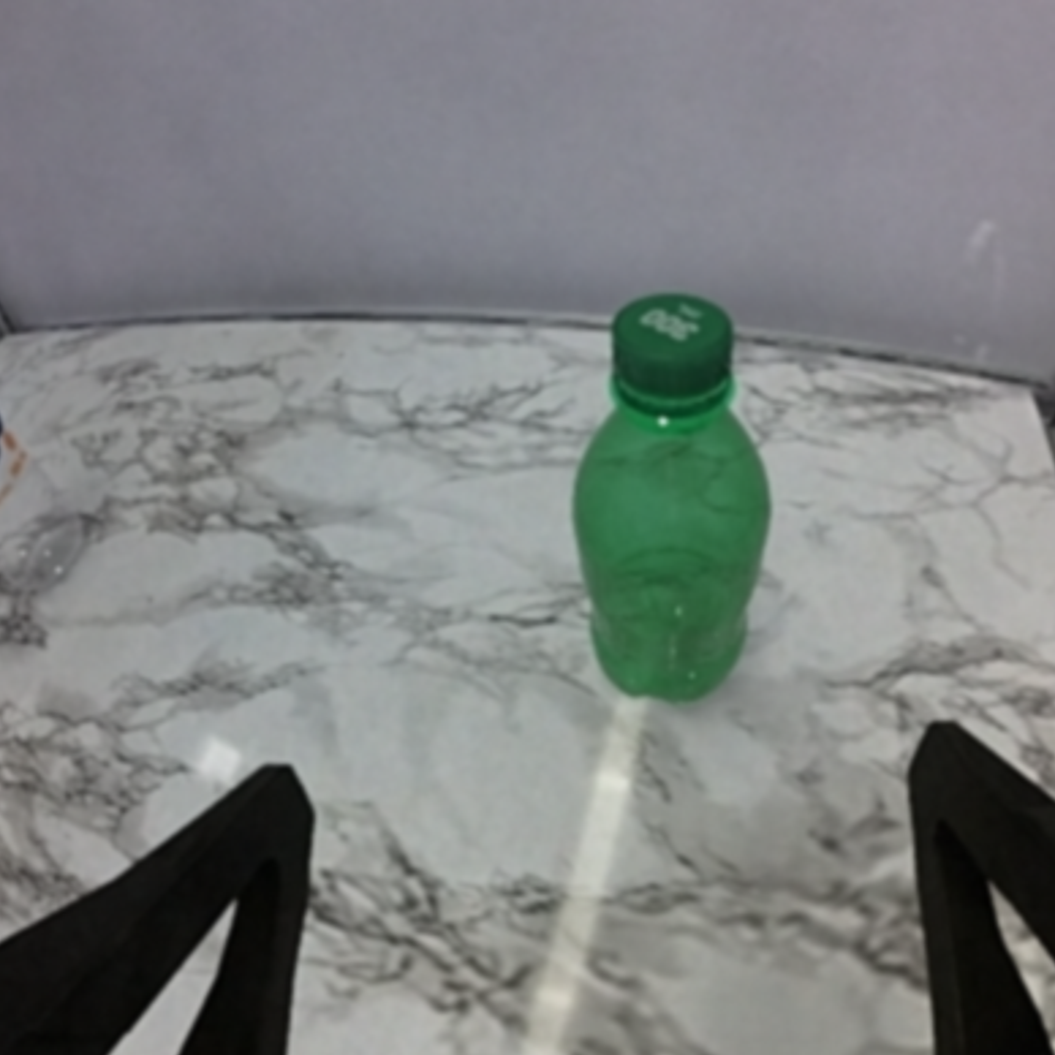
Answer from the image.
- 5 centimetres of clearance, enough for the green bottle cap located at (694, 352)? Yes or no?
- Yes.
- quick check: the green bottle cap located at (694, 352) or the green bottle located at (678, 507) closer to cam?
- The green bottle cap.
